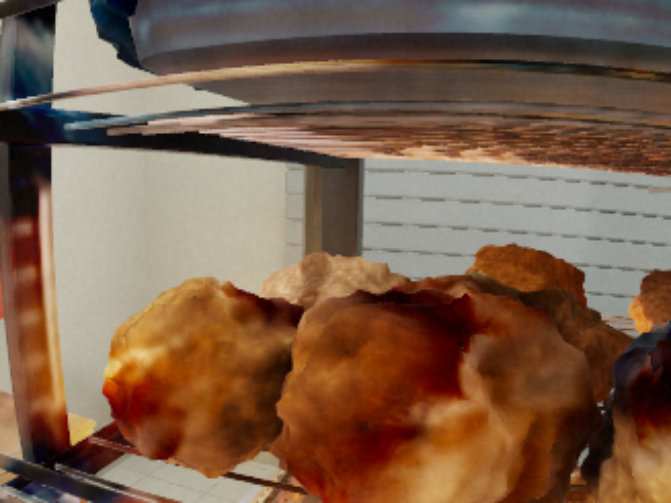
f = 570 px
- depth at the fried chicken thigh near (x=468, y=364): 12.8 cm
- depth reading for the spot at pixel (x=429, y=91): 15.6 cm
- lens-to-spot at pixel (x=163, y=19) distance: 11.6 cm
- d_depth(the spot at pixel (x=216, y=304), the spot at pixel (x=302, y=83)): 2.8 cm
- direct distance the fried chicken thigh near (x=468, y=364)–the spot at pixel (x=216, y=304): 8.5 cm
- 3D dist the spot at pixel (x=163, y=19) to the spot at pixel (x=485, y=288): 11.2 cm
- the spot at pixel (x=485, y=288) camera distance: 16.1 cm
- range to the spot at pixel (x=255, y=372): 16.0 cm
